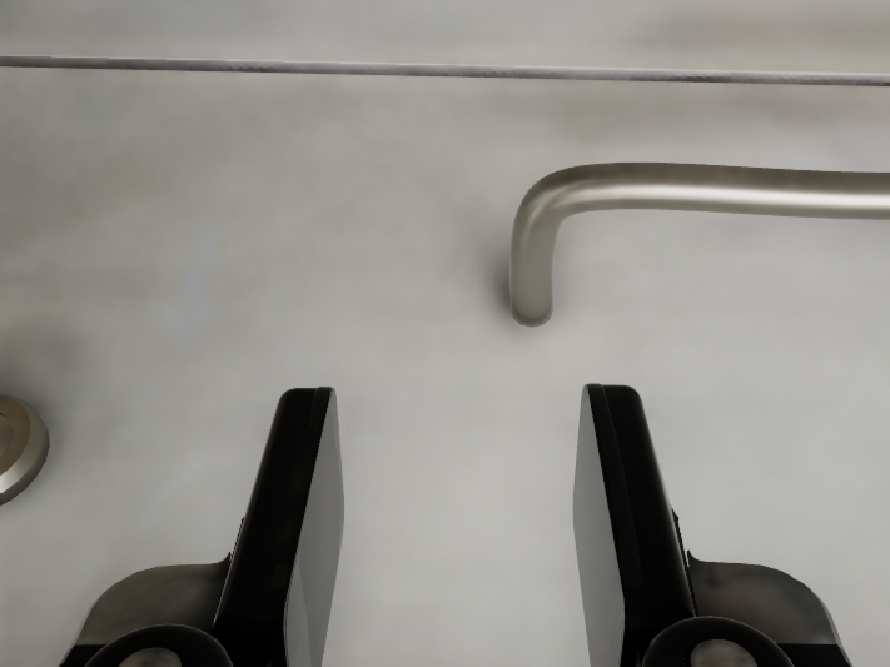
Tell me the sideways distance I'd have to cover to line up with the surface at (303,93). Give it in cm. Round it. 4 cm left
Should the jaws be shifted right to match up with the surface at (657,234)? Yes
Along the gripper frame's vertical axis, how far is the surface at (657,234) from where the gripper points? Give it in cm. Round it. 1 cm down
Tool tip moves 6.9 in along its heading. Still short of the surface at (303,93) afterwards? No
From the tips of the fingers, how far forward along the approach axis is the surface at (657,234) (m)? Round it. Approximately 0.09 m
